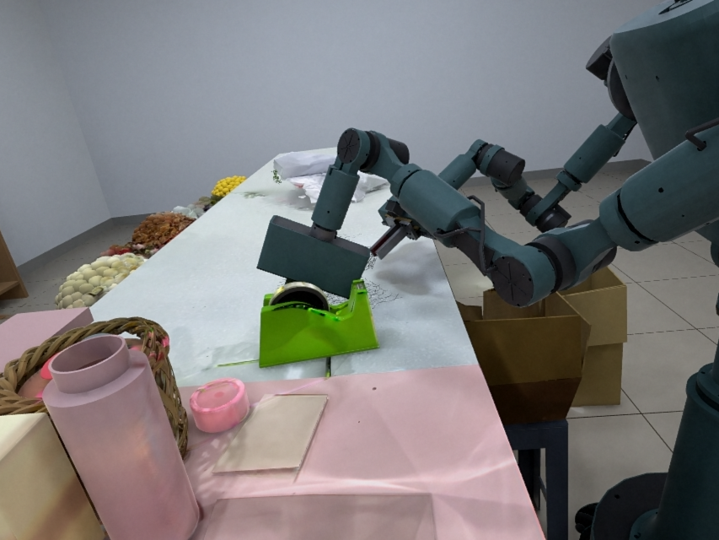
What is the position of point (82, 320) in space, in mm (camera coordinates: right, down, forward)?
(-336, 60, 544)

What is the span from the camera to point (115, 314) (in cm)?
84.7

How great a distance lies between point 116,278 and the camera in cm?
115.3

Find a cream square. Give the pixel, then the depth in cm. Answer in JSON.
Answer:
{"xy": [277, 414], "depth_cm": 52.1}

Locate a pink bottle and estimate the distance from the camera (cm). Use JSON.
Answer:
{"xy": [100, 422], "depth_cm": 31.6}

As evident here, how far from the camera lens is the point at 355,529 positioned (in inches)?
14.78

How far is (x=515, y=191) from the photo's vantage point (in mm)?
967

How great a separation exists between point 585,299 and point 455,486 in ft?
4.305

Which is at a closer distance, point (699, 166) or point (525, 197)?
point (699, 166)

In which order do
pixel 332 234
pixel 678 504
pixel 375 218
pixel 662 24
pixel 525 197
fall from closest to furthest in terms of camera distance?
pixel 662 24, pixel 332 234, pixel 678 504, pixel 525 197, pixel 375 218

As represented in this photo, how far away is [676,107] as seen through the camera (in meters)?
0.525

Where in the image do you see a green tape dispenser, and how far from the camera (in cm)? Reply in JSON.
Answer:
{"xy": [302, 338], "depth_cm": 61.1}

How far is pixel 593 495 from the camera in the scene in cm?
134.8

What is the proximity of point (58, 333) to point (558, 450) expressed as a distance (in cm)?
96.9

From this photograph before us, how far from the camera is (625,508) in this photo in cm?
101.7

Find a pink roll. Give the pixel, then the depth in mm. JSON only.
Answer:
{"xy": [224, 401], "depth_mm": 517}

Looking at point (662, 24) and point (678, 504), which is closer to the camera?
point (662, 24)

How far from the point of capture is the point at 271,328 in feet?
1.968

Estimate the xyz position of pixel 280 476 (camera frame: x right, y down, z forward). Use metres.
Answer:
(-0.078, 0.202, 0.441)

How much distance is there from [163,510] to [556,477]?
0.930 m

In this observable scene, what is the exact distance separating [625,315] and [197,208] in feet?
5.329
